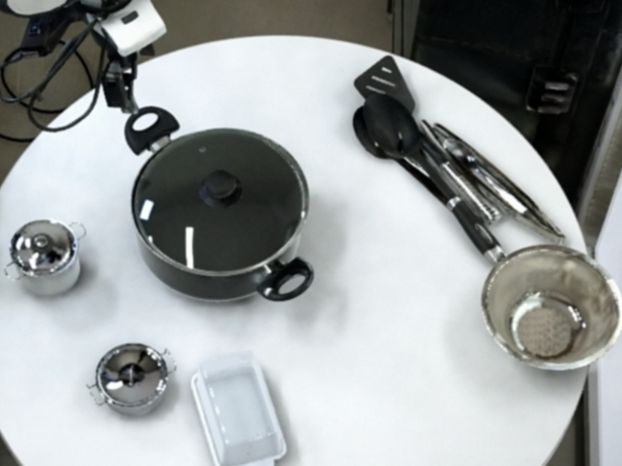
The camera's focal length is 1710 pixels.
camera range to the black pot near [195, 287]:
2.4 m
depth reading for the plastic container near [232, 395]:
2.3 m
the glass pot lid near [191, 223] depth estimate:
2.4 m
the kitchen utensils near [455, 174] depth (from camera):
2.6 m
